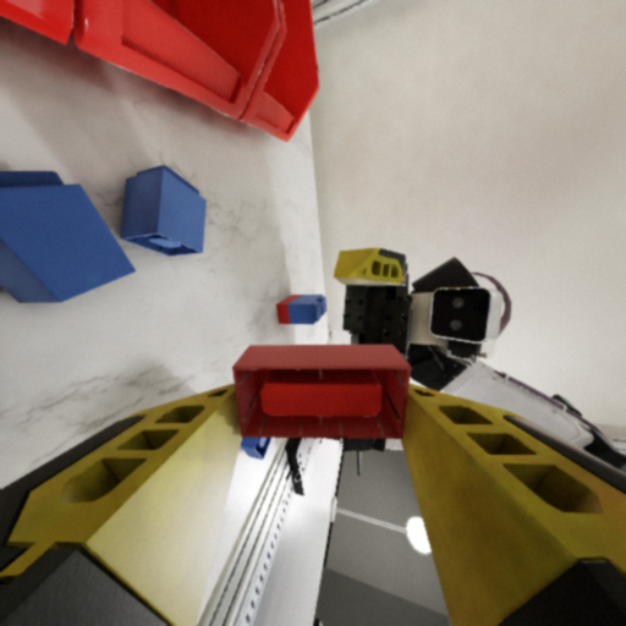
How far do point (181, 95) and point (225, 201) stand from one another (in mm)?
75

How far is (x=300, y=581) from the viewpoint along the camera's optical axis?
1.399 ft

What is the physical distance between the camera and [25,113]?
91 mm

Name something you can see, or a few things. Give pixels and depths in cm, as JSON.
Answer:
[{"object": "red container", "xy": [283, 87], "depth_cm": 24.9}, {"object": "blue toy brick", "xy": [70, 250], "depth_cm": 8.2}]

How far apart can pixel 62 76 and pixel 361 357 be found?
0.20 metres

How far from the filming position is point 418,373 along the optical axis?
273 millimetres

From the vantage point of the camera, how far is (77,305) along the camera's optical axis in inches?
4.22

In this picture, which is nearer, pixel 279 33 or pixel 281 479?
pixel 279 33

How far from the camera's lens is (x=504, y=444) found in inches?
2.10

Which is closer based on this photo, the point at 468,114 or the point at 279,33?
the point at 279,33

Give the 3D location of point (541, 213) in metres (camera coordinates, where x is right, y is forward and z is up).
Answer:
(0.497, 0.451, 0.217)

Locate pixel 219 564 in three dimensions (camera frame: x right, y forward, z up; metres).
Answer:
(-0.093, 0.206, -0.251)

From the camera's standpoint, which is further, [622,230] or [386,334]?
[622,230]

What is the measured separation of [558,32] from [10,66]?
723 mm

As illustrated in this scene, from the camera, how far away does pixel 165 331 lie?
152 mm

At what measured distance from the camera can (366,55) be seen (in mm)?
435

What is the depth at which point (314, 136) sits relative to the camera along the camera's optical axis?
514 millimetres

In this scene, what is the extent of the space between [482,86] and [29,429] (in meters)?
0.74
